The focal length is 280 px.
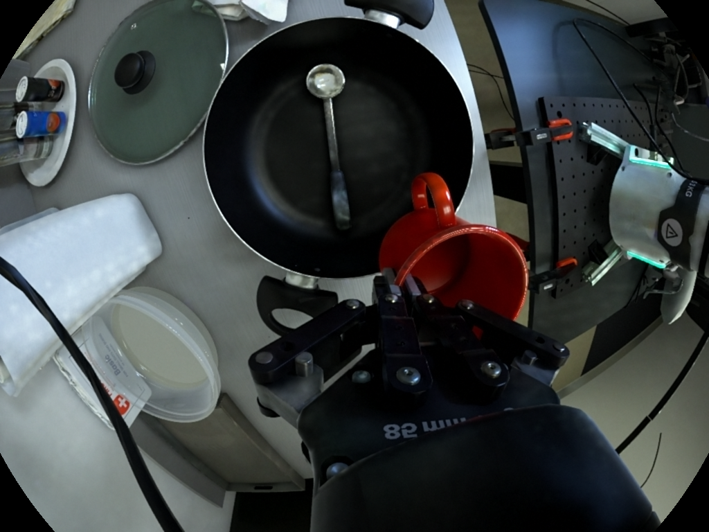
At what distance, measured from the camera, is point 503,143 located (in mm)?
311

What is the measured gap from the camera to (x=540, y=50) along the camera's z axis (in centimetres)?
23.0

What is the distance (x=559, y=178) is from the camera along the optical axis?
288mm

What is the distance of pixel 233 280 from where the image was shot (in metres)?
0.36

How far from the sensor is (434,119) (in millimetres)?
279

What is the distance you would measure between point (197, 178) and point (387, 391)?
1.143 ft

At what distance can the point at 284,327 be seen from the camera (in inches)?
10.65

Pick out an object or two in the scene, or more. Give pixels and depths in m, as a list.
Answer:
- clear plastic round container (146,294): 0.316 m
- white plate (59,162): 0.236 m
- gray tray (222,451): 0.524 m

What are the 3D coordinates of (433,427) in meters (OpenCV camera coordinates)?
(0.021, 0.042, 0.062)

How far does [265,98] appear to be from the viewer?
267 millimetres

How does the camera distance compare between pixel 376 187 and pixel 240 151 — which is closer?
pixel 240 151

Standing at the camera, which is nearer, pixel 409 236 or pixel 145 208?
pixel 409 236

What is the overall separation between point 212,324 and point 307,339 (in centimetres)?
36.4

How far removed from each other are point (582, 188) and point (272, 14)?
466mm

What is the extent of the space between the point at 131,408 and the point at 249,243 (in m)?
0.46

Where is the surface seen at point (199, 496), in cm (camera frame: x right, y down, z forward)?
(-42.2, 62.8, 48.1)

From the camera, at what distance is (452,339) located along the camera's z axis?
0.293 ft

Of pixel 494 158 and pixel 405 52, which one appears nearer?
pixel 405 52
